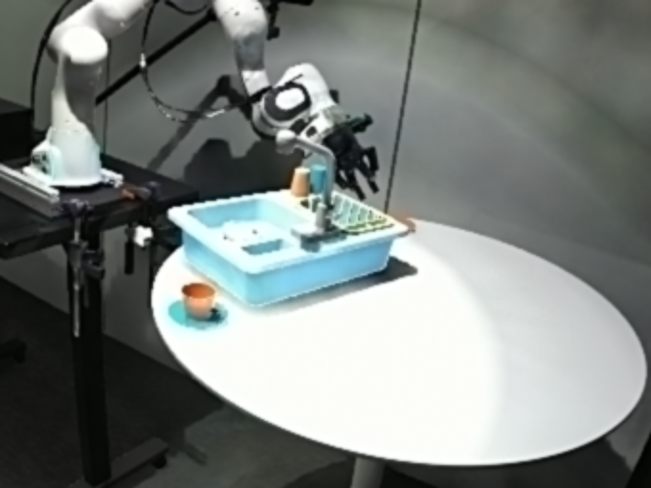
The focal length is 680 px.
Find the distance between the grey faucet seen at (322,226) and the camera.
Approx. 1.20 m
does the camera sit more than 0.7 m from the blue toy sink seen at (211,217)
(Y/N)
Y
I'm checking: point (280,96) further than 0.9 m from the camera? (Y/N)
Y
